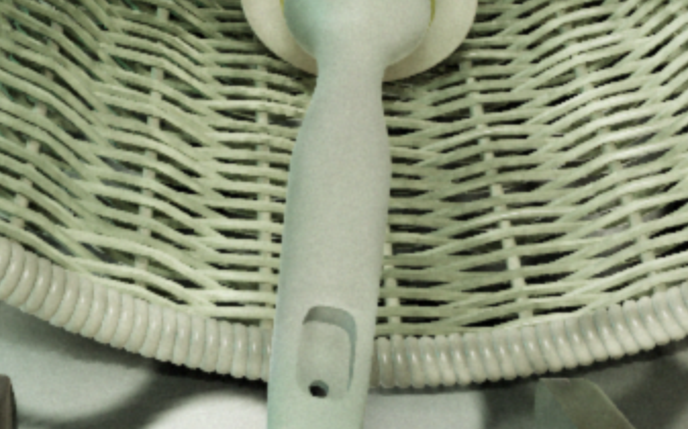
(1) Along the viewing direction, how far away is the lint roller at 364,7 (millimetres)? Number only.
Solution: 333
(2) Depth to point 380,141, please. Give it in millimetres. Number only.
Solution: 315
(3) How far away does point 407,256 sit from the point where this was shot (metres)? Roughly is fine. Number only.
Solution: 0.34
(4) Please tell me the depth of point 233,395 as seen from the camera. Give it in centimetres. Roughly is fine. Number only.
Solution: 32
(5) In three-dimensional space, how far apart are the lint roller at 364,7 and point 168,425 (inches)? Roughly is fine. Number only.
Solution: 4
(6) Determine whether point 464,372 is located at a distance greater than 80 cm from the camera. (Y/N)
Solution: N
